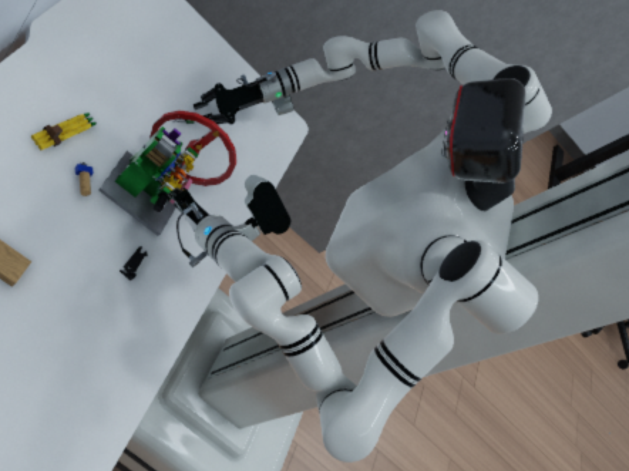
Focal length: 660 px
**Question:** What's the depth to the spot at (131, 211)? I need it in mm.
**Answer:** 1213 mm.

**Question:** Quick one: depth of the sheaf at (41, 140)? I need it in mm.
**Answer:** 1141 mm.

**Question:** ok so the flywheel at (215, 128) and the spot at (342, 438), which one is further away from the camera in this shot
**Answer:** The flywheel at (215, 128).

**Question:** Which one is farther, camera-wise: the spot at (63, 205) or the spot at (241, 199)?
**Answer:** The spot at (241, 199).

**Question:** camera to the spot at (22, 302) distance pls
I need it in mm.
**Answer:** 1019 mm.

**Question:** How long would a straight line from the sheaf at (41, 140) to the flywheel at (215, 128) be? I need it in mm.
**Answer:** 311 mm.

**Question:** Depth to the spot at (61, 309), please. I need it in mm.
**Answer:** 1060 mm.

